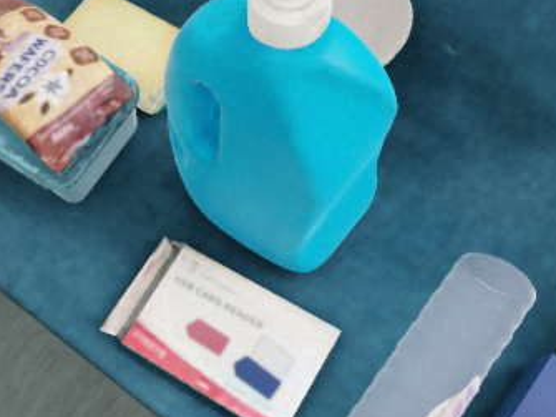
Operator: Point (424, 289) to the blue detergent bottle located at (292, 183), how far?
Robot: 17.5 cm.
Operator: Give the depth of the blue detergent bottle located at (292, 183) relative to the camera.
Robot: 36.7 cm.
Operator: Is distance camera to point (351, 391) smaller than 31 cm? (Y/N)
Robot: N.
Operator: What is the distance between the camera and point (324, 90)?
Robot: 31.3 cm.
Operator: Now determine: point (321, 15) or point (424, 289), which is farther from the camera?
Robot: Point (424, 289).
